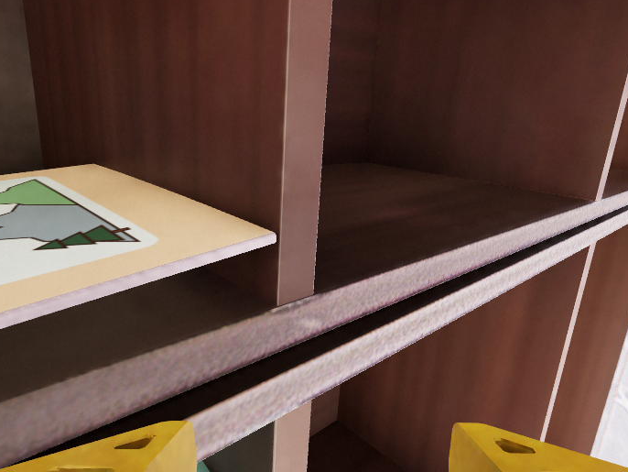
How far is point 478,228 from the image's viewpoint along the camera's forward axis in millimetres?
287

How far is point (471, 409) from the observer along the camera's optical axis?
1.753 ft

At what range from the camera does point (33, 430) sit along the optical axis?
10.7cm

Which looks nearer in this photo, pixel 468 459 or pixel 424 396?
pixel 468 459

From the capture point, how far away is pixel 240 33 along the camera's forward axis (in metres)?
0.15

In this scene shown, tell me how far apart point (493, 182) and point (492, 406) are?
255 millimetres

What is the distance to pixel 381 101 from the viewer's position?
22.44 inches

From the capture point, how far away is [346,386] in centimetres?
68.7

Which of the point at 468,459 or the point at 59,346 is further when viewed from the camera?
the point at 59,346

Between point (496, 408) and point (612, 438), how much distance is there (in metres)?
0.56

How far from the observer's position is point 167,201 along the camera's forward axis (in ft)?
0.60

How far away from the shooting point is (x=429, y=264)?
0.737ft

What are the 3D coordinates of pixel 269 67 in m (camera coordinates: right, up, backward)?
(-0.014, 0.053, -0.140)

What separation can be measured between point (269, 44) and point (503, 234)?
203mm

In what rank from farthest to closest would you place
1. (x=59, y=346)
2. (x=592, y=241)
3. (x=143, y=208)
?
1. (x=592, y=241)
2. (x=143, y=208)
3. (x=59, y=346)

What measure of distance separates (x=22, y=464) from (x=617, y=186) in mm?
620

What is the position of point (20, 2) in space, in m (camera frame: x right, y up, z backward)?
(-0.200, 0.159, -0.306)
